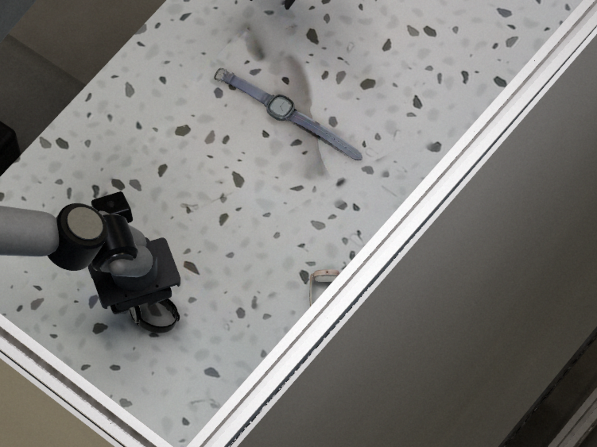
Guess how far the black wristwatch located at x=168, y=305 is from the lens. Answer in a sentence.
The black wristwatch located at x=168, y=305 appears at a camera distance of 13.7 ft.
Is it more than 33 ft from the camera to the grey wristwatch located at x=286, y=108?
No.
Depth reading at the point at x=263, y=398? Answer in a sentence.
The point at x=263, y=398 sits 10.8 ft from the camera.
From this vantage point, how far off is the point at x=366, y=97? Answer in a sentence.
As far as I can tell, the point at x=366, y=97 is 14.2 ft from the camera.
